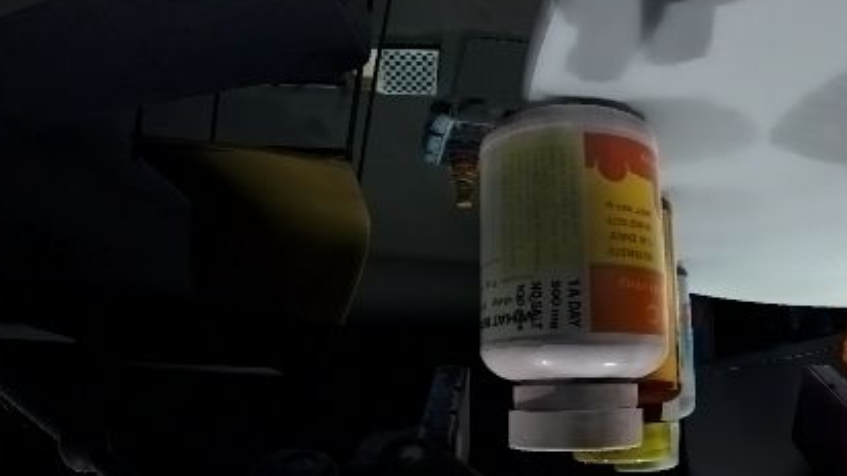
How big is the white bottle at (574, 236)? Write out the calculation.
Actual span ≈ 7.7 cm
Endpoints: (574, 104), (574, 385)
Span in pixels = 385 − 104 = 281 px
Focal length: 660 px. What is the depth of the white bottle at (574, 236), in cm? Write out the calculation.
Distance from the camera = focal length × actual span / span in pixels = 660 × 7.7 / 281 = 18.1 cm
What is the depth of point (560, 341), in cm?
16.9
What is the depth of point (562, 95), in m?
0.179
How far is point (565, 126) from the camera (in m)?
0.179
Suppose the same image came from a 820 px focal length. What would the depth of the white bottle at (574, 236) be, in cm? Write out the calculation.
Distance from the camera = focal length × actual span / span in pixels = 820 × 7.7 / 281 = 22.5 cm
